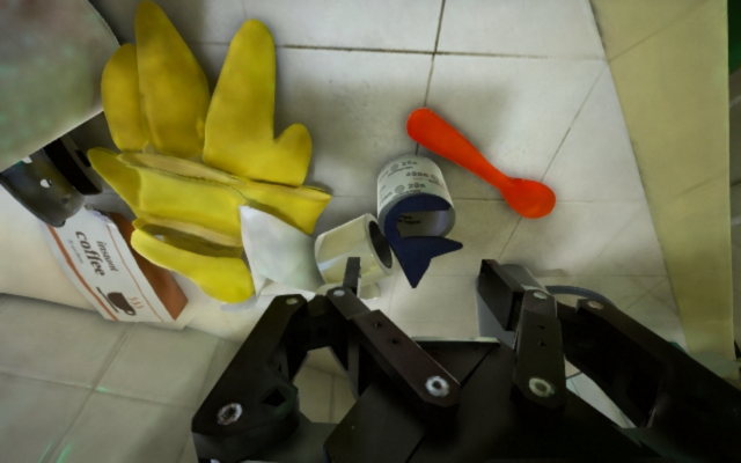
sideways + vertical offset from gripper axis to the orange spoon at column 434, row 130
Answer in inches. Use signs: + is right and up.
+0.7, +3.2

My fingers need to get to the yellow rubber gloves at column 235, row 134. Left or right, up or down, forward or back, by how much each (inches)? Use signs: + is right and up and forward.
-4.2, +3.0, +0.7

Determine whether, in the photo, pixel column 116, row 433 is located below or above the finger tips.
below

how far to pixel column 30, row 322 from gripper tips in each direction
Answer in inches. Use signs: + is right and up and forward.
-14.6, -4.0, +3.5

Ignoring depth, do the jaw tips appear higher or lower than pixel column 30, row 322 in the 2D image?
higher

